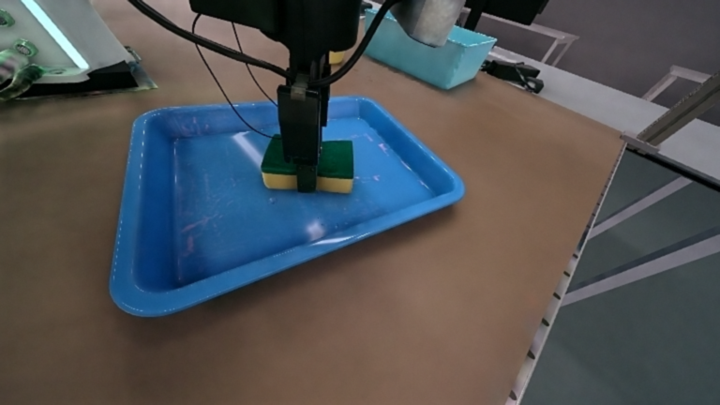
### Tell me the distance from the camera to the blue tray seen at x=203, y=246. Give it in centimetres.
19.2 cm.

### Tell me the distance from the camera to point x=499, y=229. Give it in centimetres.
26.9 cm.

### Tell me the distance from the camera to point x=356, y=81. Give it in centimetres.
52.0 cm.

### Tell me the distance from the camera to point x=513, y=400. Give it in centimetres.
15.9 cm.

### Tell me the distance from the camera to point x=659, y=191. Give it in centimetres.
100.4 cm.

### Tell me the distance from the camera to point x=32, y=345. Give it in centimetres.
13.6 cm.

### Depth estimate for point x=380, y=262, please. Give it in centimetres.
21.2 cm.

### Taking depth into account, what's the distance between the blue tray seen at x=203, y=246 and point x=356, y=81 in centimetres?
48.6 cm.

